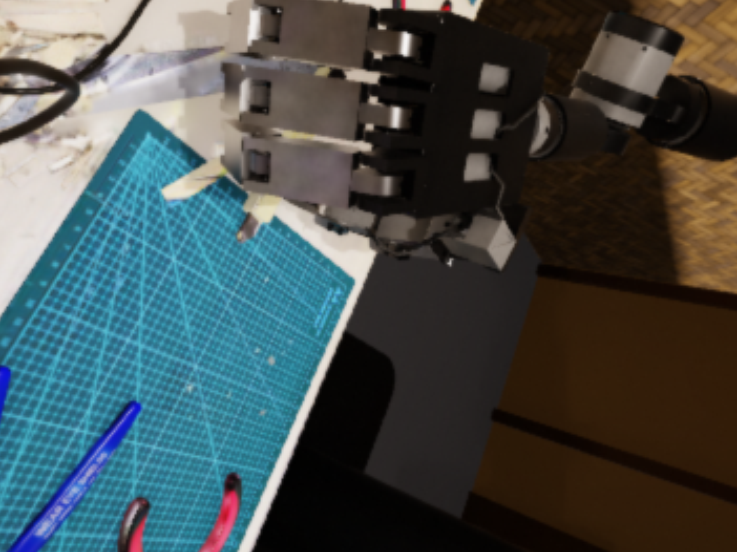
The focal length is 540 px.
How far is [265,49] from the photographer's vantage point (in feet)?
0.800

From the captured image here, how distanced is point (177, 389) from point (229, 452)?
0.230 feet

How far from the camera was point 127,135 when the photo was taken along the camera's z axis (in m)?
0.293

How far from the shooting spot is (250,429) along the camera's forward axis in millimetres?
400

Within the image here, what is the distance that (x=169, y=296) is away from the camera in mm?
330

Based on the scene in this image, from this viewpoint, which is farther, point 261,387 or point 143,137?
point 261,387

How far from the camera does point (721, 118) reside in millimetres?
489

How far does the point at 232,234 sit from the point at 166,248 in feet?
0.149

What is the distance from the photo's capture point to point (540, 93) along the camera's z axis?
335mm

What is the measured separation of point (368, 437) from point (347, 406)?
4.69 inches

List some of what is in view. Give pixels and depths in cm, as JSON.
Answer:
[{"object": "red pliers", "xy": [137, 511], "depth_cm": 32.9}, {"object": "teal cutting mat", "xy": [248, 334], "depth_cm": 38.2}]

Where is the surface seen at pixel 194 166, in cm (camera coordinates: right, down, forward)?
(-10.2, -6.6, 32.6)

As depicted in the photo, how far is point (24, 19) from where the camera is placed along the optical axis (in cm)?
24.8

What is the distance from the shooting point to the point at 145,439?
33.6cm

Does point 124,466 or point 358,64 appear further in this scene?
point 124,466

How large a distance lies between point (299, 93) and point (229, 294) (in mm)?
163

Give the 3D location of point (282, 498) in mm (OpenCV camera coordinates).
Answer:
(-118, 309, 789)

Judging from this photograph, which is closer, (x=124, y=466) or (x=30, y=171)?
(x=30, y=171)
